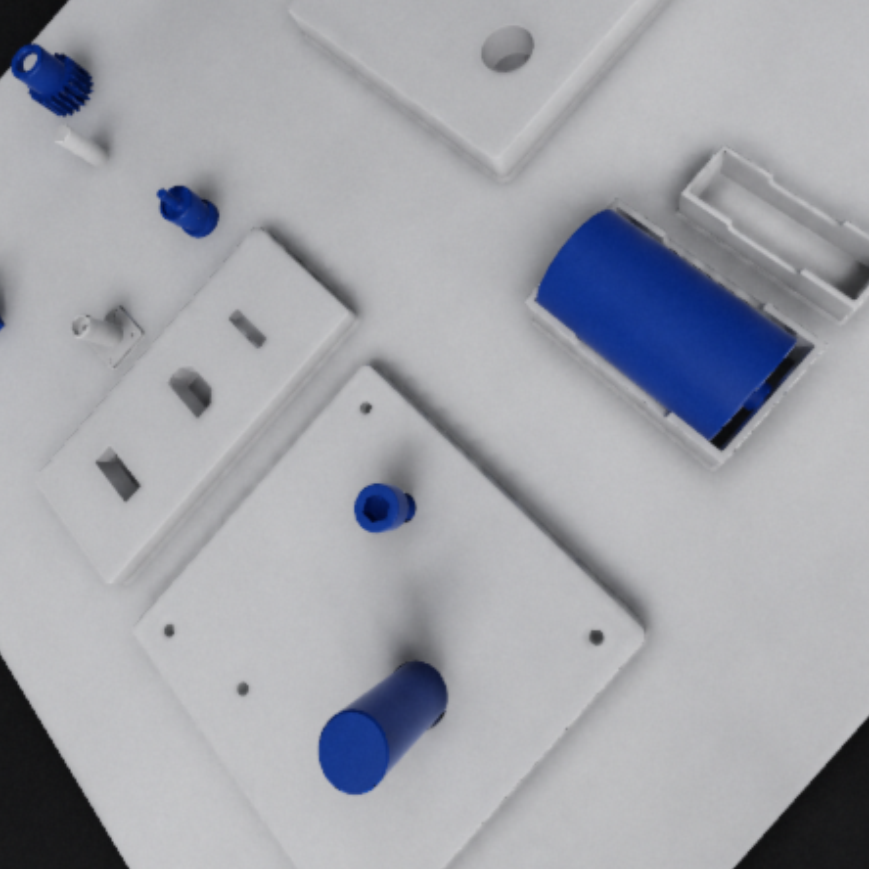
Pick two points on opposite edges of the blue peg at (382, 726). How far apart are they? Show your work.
True span: about 1.7 cm
Edge pixels: (354, 700), (408, 749)
Apparent span = sqrt((408 - 354)^2 + (749 - 700)^2) = 73 px
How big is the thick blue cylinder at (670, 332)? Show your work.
True span: about 6.1 cm
Edge pixels: (557, 252), (763, 397)
Apparent span = sqrt((763 - 557)^2 + (397 - 252)^2) = 252 px
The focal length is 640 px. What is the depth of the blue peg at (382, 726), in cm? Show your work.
Depth = focal length * true span / apparent span = 640 * 1.7 / 73 = 14.9 cm
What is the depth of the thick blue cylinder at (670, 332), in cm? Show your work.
Depth = focal length * true span / apparent span = 640 * 6.1 / 252 = 15.5 cm
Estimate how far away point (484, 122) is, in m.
0.20
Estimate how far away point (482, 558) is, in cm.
17.5
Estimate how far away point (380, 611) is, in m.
0.18
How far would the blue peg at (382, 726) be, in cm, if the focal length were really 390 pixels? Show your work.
Depth = focal length * true span / apparent span = 390 * 1.7 / 73 = 9.1 cm
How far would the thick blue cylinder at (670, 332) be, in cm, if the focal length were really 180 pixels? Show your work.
Depth = focal length * true span / apparent span = 180 * 6.1 / 252 = 4.4 cm
